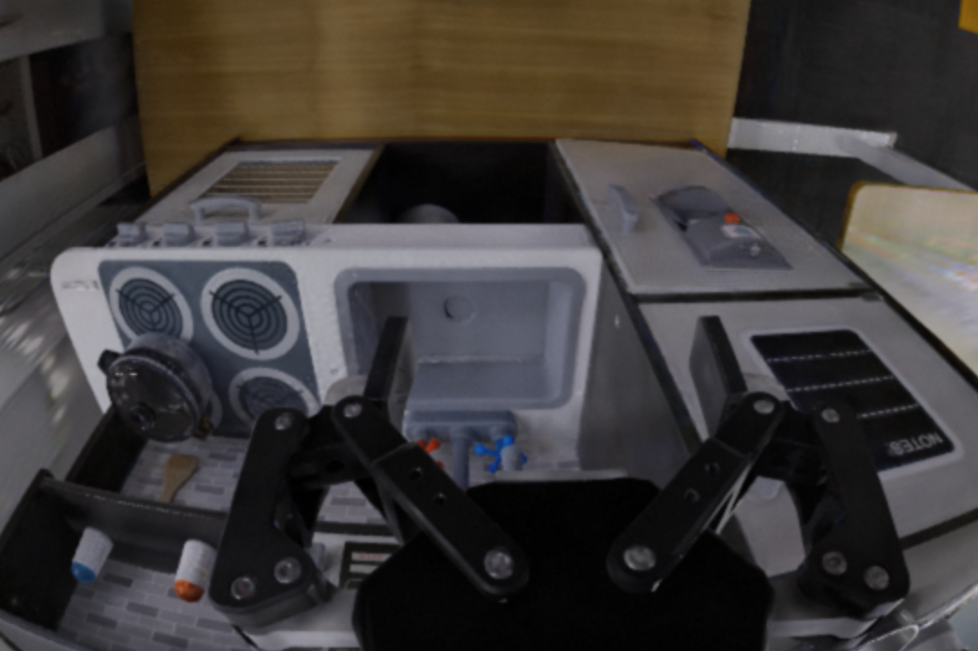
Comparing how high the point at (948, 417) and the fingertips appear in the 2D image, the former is lower.
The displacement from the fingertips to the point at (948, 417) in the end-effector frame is 31.7 cm to the right, 16.8 cm down and 7.7 cm forward.
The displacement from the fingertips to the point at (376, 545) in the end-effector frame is 13.6 cm to the left, 29.5 cm down and 7.7 cm forward.
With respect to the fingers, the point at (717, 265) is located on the right.
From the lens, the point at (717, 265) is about 53.3 cm away.
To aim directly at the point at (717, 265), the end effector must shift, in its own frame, down.
